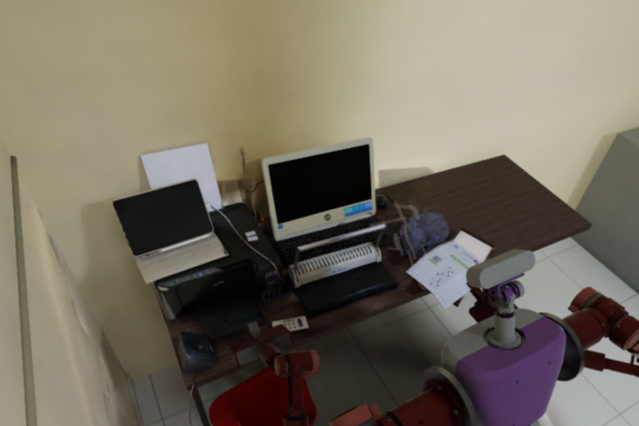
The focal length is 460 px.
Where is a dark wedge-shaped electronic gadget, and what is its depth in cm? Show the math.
Position in the image: (191, 359)
Edges: (188, 331), (201, 369)
Size in the image = sqrt((201 - 188)**2 + (369 - 331)**2) = 40 px
True size ~ 12.0 cm
Depth = focal length * true size / size in the image = 460 * 12.0 / 40 = 138.0 cm
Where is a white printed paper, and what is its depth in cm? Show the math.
Position in the image: (443, 268)
Edges: (427, 251), (468, 290)
Size in the image = sqrt((468 - 427)**2 + (290 - 251)**2) = 57 px
True size ~ 20.5 cm
Depth = focal length * true size / size in the image = 460 * 20.5 / 57 = 165.4 cm
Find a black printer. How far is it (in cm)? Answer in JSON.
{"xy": [243, 274], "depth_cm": 150.4}
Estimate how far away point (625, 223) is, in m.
2.862
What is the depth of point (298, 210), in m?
1.772
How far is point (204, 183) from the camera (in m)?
1.582
